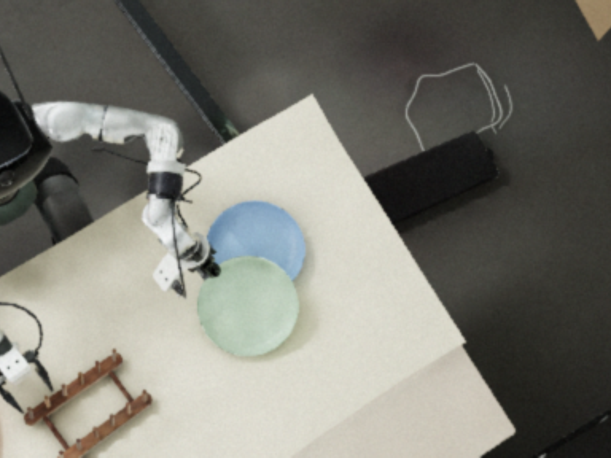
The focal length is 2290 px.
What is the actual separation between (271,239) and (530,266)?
1018 millimetres

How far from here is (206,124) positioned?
5.282m

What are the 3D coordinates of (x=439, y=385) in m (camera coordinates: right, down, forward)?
(0.255, 0.297, 4.348)

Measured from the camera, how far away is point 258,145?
4456 mm

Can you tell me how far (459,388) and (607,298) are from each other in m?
0.972

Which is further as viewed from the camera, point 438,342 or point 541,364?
point 541,364

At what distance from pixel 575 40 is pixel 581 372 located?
0.799m

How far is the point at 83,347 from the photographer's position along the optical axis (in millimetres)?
4328

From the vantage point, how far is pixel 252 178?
4.437 meters

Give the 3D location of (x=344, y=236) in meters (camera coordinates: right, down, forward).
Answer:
(0.075, 0.014, 4.416)

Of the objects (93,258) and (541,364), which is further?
(541,364)

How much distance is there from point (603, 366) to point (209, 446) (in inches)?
48.70

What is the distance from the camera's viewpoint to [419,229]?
17.201 feet

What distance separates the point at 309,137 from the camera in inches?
175.83

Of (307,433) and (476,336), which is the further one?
(476,336)

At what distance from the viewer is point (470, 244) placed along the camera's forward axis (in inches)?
206.32

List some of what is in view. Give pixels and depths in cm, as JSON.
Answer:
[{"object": "green plate", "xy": [242, 301], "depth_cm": 433.9}, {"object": "wooden dish rack", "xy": [88, 446], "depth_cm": 426.0}]

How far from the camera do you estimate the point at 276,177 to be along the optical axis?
444.0cm
